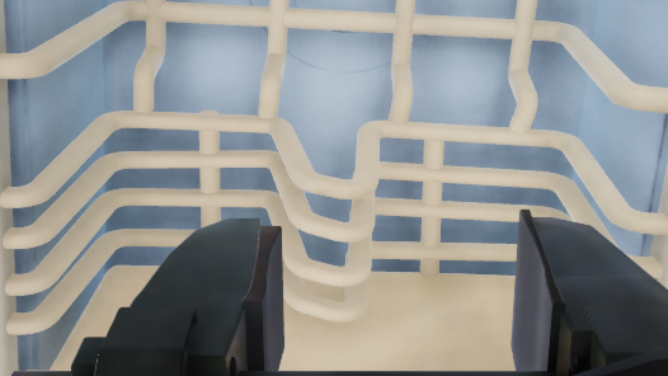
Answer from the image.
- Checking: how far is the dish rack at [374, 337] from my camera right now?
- Looks like 20.9 centimetres.
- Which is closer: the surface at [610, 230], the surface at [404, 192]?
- The surface at [610, 230] is closer.
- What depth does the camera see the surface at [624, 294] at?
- Looks like 13.7 centimetres.
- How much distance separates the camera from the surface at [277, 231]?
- Maybe 16.4 centimetres.
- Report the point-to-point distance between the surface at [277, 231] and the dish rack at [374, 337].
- The distance is about 5.3 centimetres.
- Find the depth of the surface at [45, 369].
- It's 20.9 centimetres away.
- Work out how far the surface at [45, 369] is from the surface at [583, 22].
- The distance is about 13.6 centimetres.
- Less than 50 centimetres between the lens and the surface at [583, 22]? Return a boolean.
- True
